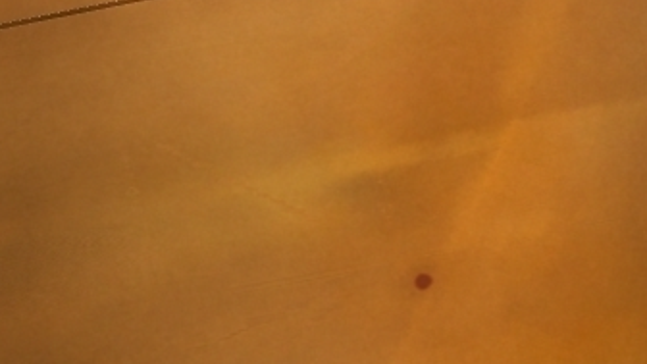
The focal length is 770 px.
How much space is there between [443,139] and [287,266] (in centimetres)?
8.0

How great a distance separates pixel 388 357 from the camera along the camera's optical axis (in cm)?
31.2

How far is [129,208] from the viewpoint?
1.047 feet

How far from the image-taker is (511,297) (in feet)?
0.991

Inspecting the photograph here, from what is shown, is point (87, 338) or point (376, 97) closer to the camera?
point (376, 97)

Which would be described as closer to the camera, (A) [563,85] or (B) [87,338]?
(A) [563,85]

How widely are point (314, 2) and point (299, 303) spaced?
4.63 inches

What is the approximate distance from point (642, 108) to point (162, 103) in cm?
18.6

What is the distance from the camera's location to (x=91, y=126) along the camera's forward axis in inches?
12.50

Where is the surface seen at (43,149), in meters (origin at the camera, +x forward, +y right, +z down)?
(0.321, -0.107, -0.012)

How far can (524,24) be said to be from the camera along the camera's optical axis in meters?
0.290

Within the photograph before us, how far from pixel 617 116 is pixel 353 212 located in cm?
11.0

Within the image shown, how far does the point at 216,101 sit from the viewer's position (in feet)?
1.015

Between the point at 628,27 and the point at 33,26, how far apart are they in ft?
0.743

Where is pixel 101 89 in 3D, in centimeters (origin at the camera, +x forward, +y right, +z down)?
(31.5, -8.4, -3.5)

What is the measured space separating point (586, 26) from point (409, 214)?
0.100 meters

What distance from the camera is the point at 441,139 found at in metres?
0.299

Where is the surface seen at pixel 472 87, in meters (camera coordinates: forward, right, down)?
(0.295, 0.058, -0.036)

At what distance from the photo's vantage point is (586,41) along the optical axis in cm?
28.7

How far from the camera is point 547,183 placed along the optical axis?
0.968 feet
